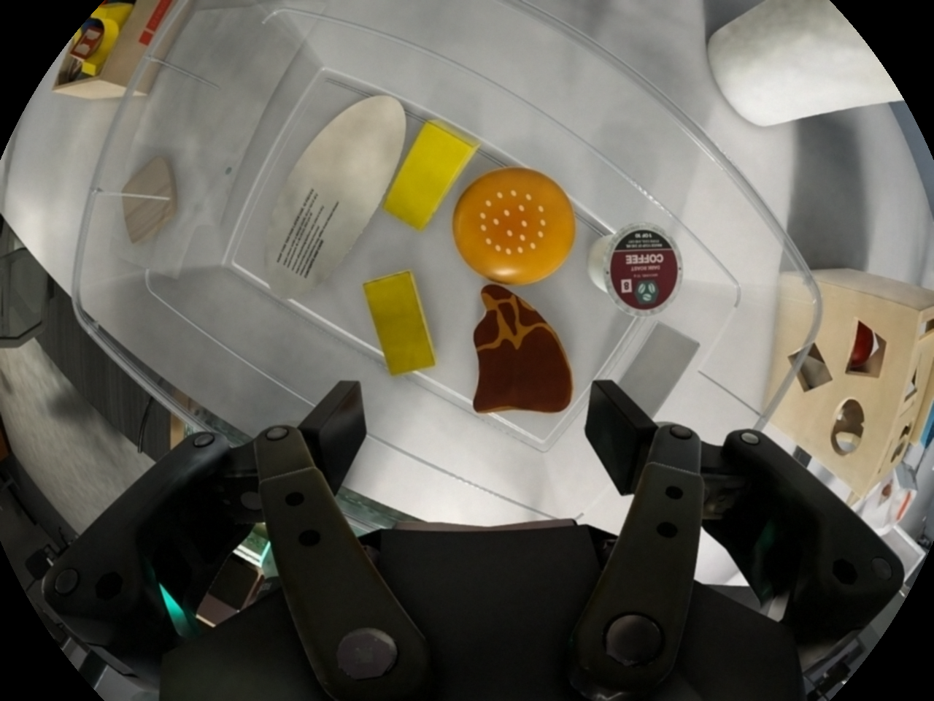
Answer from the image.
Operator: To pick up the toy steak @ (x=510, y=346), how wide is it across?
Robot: 5.4 centimeters
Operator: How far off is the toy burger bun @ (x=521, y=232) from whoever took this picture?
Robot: 18.2 centimeters
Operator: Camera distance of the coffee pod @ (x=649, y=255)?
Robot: 15.8 centimeters
